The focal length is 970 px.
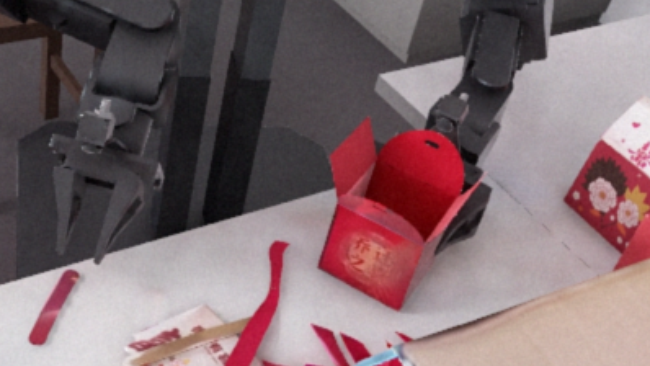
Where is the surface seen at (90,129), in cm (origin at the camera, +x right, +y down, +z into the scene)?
(-19.8, -4.5, 80.9)

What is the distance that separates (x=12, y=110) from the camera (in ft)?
7.359

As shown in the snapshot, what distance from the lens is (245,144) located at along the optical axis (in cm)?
156.9

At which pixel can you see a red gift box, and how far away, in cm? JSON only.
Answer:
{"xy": [412, 185], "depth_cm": 99.5}

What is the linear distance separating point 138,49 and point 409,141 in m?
0.285

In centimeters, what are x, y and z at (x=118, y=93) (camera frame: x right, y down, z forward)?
(-19.5, -8.4, 90.8)

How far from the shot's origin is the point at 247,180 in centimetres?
162.2

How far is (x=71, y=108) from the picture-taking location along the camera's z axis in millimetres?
2295

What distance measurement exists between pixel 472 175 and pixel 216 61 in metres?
1.650

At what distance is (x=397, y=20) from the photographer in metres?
2.728

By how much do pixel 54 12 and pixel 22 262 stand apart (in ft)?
2.405

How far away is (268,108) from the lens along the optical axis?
8.097 feet

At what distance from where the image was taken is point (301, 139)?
6.521 ft

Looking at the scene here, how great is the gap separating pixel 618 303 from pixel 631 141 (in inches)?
16.07

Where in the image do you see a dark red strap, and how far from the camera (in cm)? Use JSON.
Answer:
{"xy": [69, 275], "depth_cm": 90.2}

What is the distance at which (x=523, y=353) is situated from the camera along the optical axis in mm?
664
